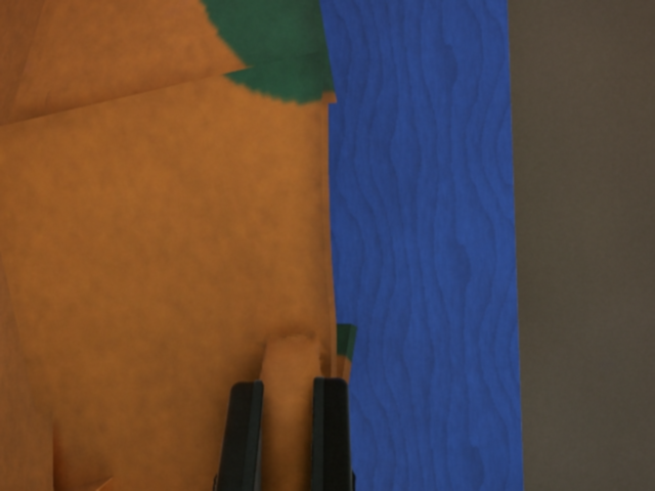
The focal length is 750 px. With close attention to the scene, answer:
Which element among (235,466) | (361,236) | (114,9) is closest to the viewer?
(235,466)

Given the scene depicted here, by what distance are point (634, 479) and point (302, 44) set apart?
25.9 centimetres

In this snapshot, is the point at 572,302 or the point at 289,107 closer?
the point at 289,107

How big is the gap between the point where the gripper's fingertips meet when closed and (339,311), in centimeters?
9.4

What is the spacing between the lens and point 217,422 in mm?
148

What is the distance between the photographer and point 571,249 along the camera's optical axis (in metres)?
0.322

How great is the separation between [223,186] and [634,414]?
24.5 cm

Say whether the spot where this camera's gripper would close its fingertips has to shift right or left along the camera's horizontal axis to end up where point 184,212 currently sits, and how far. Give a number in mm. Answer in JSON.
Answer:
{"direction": "left", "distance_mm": 21}

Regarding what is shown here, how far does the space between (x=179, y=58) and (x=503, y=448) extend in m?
0.155

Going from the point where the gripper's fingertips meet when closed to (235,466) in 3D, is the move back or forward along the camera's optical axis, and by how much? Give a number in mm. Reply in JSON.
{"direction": "back", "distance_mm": 23}

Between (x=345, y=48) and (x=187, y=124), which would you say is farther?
(x=345, y=48)

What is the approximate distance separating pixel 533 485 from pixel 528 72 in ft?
0.584

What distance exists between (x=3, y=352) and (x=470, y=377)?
137 millimetres

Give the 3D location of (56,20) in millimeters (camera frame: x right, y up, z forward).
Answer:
(-62, 51, 171)

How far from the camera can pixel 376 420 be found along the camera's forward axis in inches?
9.27

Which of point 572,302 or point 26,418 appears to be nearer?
point 26,418

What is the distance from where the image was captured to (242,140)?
147 millimetres

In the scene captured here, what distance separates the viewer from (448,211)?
9.29 inches

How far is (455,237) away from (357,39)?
0.070 m

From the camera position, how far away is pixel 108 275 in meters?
0.150

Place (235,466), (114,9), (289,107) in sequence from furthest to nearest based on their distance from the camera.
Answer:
1. (114,9)
2. (289,107)
3. (235,466)

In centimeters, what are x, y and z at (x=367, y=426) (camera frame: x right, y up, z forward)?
(1.3, -5.7, 23.5)

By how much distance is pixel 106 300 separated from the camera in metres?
0.150

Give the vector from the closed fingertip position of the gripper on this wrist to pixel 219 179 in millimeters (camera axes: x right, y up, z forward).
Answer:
(-14, 45, 4)

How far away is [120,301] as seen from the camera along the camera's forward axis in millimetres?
150

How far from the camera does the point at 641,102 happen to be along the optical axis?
0.322 m

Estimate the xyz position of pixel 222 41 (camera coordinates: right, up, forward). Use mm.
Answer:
(-22, 43, 156)
